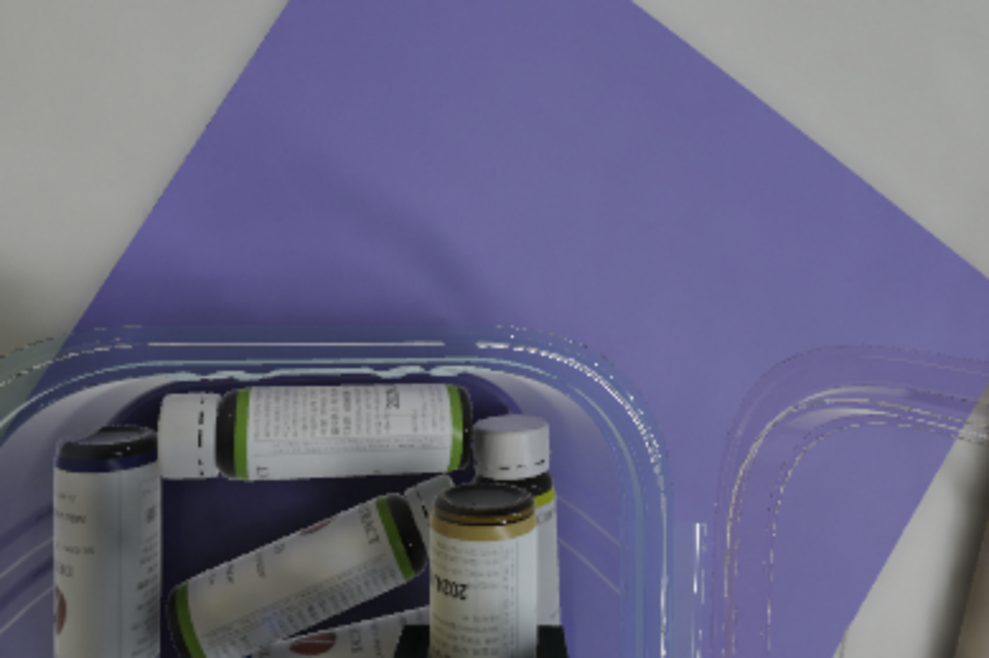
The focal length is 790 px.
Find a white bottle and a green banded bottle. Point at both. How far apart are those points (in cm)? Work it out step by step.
White bottle: at (466, 577), depth ≈ 16.7 cm
Green banded bottle: at (319, 583), depth ≈ 20.0 cm
Offset across the image ≈ 4.1 cm
Depth offset = 20.0 - 16.7 = 3.3 cm
Straight-line distance = sqrt(offset across the image^2 + depth offset^2) = sqrt(4.1^2 + 3.3^2) = 5.3 cm
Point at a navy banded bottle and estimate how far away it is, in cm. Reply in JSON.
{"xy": [125, 600], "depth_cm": 19.1}
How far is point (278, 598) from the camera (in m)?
0.198
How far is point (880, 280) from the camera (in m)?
0.267
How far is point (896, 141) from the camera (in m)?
0.267
